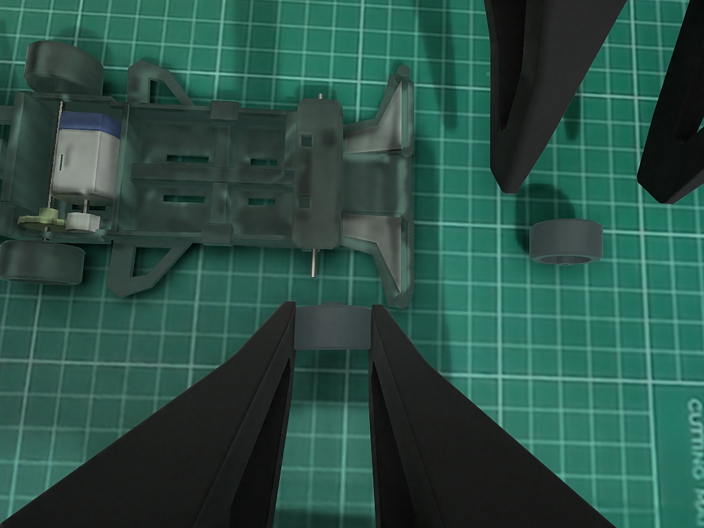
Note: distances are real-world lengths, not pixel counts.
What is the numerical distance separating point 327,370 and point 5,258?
9.9cm

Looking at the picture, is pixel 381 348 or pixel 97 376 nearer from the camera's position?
pixel 381 348

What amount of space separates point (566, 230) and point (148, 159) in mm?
136

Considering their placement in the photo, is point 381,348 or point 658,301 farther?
point 658,301

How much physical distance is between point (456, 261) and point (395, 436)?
8.6 cm

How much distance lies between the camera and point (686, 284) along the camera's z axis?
0.495ft

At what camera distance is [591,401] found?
0.144m

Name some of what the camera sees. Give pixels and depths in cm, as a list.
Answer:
- dark grey wheel [321, 331]: 10.7 cm
- grey-green car chassis [359, 195]: 14.6 cm

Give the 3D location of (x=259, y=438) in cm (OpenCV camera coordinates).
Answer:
(-2.0, 3.9, 9.7)

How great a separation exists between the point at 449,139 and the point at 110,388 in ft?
0.461

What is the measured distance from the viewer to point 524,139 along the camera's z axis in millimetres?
96

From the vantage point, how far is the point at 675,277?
0.495ft

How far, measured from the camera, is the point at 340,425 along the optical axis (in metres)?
0.140

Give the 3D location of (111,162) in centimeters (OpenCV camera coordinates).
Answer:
(-7.3, -3.1, 13.3)

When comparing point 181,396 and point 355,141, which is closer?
point 181,396

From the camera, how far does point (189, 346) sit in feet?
0.464

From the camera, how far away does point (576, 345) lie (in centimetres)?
14.6

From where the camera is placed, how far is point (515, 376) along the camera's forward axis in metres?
0.144
